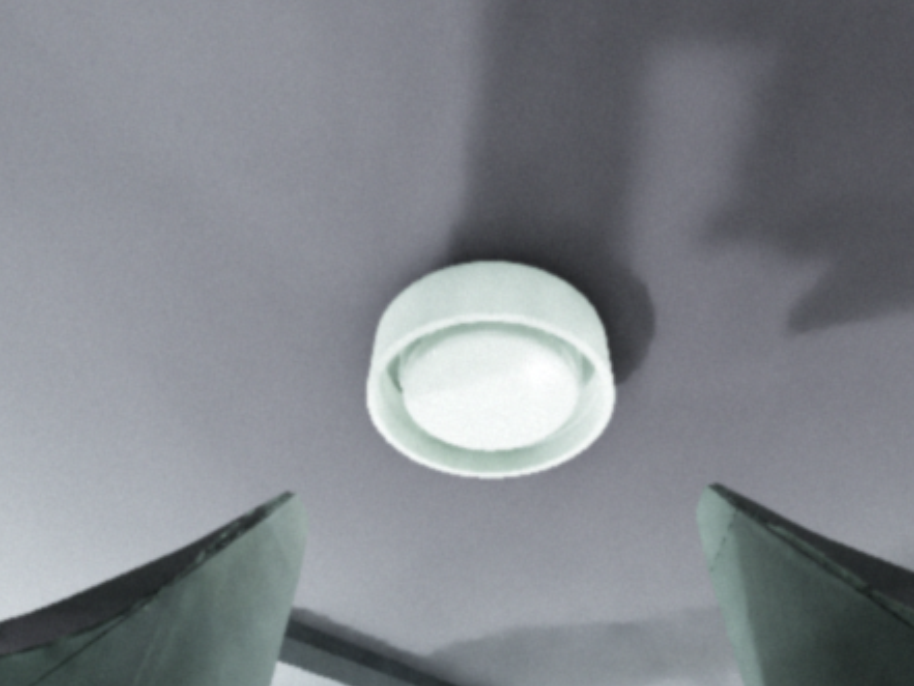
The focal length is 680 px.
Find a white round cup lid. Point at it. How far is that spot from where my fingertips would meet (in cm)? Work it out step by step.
Where the fingertips would meet: at (498, 484), depth ≈ 14.3 cm
White round cup lid: at (471, 343), depth ≈ 15.4 cm
Ahead = object depth − fingertip depth = 15.4 − 14.3 = 1.1 cm
Right of the fingertips ≈ -0.6 cm
Down from the fingertips ≈ -3.0 cm
Distance = √(ahead² + right² + down²) = √(1.1² + (-0.6)² + (-3.0)²) = 3.3 cm
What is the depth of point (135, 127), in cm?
13.6
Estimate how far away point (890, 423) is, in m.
0.202
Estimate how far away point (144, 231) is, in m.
0.154
